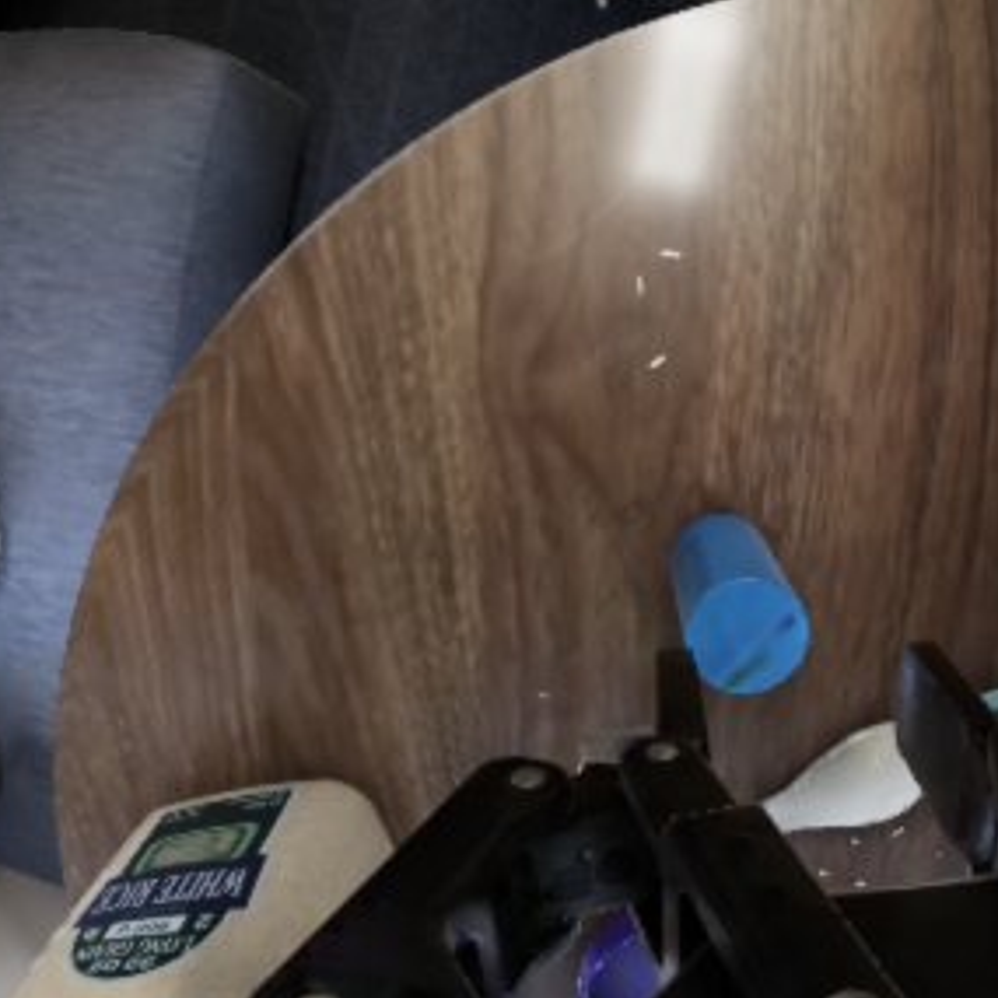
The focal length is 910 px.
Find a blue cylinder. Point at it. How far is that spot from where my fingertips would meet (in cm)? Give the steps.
Where the fingertips would meet: pixel (795, 694), depth ≈ 16.9 cm
Blue cylinder: pixel (712, 562), depth ≈ 22.3 cm
Ahead = object depth − fingertip depth = 22.3 − 16.9 = 5.4 cm
Right of the fingertips ≈ -1.1 cm
Down from the fingertips ≈ -2.5 cm
Total distance = √(ahead² + right² + down²) = √(5.4² + (-1.1)² + (-2.5)²) = 6.1 cm
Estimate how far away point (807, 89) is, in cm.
22.8
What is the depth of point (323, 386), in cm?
25.2
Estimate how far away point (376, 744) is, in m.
0.285
